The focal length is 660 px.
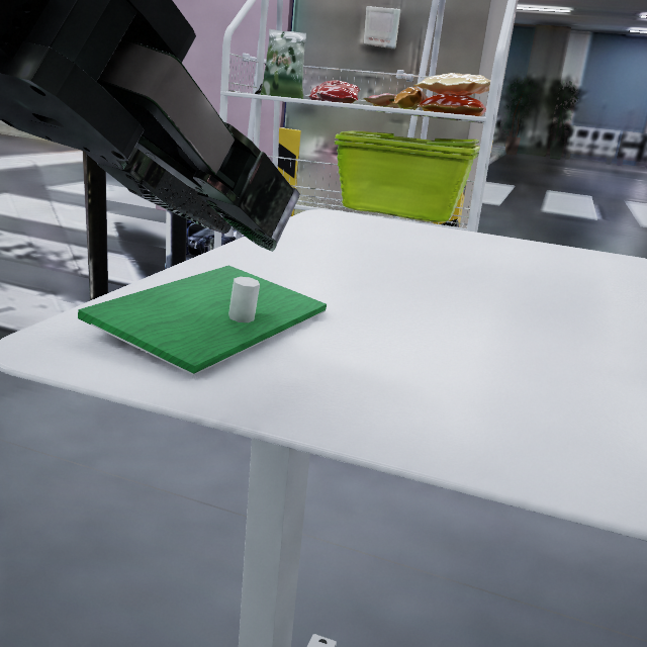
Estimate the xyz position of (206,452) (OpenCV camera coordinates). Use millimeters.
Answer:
(-312, 345, 1773)

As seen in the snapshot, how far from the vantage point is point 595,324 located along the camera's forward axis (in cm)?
53.1

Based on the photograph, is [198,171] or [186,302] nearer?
[198,171]

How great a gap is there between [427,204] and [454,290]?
117.4 centimetres

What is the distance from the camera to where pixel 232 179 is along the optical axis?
11.18 inches

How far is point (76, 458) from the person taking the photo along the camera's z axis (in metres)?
1.685

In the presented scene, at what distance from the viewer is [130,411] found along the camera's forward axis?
1941 mm

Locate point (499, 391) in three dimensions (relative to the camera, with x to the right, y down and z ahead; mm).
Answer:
(104, 40, 390)

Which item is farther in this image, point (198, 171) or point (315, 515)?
point (315, 515)

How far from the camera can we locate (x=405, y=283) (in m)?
0.590

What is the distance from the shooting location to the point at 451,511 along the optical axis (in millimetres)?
1630

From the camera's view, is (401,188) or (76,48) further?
(401,188)

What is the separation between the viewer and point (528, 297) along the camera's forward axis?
23.00 inches

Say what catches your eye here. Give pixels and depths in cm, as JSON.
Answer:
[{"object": "lid", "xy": [208, 303], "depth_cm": 44.6}, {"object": "green basket", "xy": [395, 184], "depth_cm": 172.0}, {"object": "snack bag", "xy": [348, 91], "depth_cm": 169.0}, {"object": "wire cart", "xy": [485, 150], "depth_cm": 159.4}, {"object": "rack", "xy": [441, 13], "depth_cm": 204.2}, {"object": "green food bag", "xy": [284, 65], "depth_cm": 171.4}]

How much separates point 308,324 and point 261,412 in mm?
140

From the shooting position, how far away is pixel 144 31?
0.771 feet

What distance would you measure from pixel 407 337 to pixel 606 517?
0.205 metres

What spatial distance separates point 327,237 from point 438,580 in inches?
36.98
